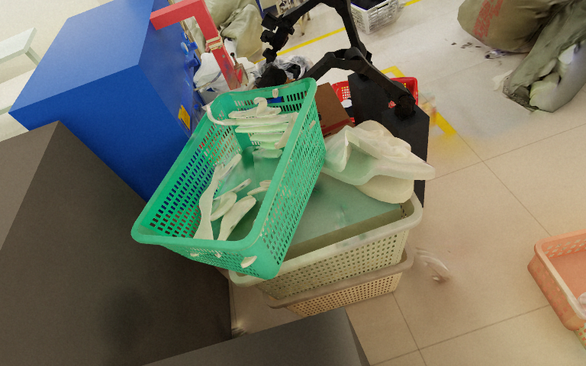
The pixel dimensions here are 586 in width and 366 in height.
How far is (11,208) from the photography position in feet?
2.493

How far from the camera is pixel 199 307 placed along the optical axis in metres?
1.440

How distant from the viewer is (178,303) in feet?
4.225

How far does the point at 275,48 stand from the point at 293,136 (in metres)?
0.897

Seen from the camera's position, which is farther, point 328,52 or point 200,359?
point 328,52

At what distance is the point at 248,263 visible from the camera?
786mm

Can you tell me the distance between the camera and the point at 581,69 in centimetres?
191.4

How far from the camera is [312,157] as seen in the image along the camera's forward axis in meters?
1.043

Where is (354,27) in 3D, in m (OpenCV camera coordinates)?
(0.264, -0.668, 1.423)

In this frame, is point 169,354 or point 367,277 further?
point 367,277

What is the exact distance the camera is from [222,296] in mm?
1725

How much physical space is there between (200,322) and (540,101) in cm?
229.9

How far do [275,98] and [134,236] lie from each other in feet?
3.447

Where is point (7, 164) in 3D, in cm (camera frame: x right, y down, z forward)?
(-76.8, -5.0, 88.9)

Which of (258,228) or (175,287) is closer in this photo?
(258,228)

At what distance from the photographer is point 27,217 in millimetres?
766

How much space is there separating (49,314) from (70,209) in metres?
0.281
